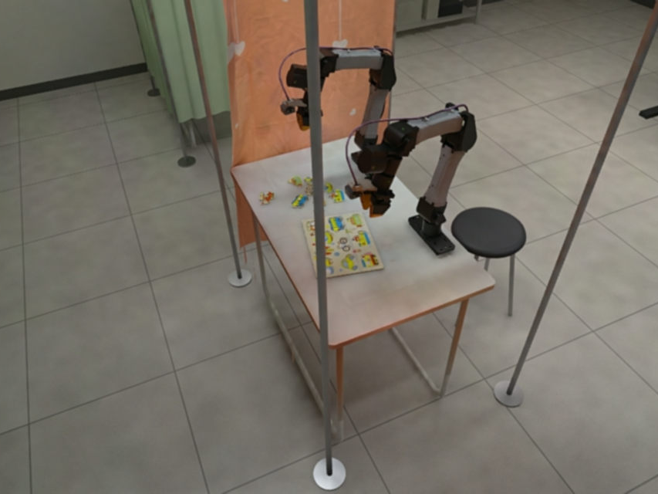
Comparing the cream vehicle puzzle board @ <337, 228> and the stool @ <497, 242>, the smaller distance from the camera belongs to the cream vehicle puzzle board.
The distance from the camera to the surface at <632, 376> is 2.26 m.
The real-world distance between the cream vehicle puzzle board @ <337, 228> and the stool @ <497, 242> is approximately 0.75 m.
